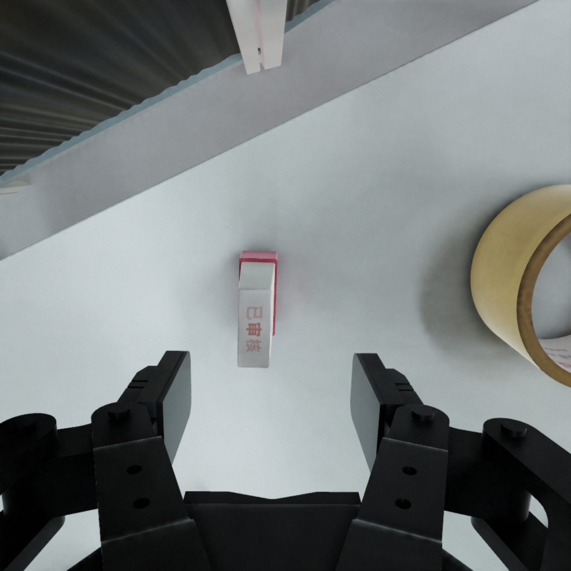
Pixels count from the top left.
camera distance: the spot at pixel <146, 446> less than the yellow tape roll at pixel <501, 281>?
Answer:
Yes.
Has the spot at pixel <73, 298> got more than 30 centimeters of space between it and the camera?
Answer:
No.
Which has the lower depth value, the spot at pixel <400, 243> or the spot at pixel <243, 311>?
Answer:
The spot at pixel <243, 311>.
which of the spot at pixel <347, 248> and the spot at pixel <439, 462> does the camera see from farther away
Answer:
The spot at pixel <347, 248>.
How far back from the lens is the spot at pixel <516, 543>?
Answer:
Around 10 centimeters.
Judging from the image, how far is the yellow tape roll at pixel <501, 281> from the spot at pixel <400, 243>?
Answer:
Around 5 centimeters.
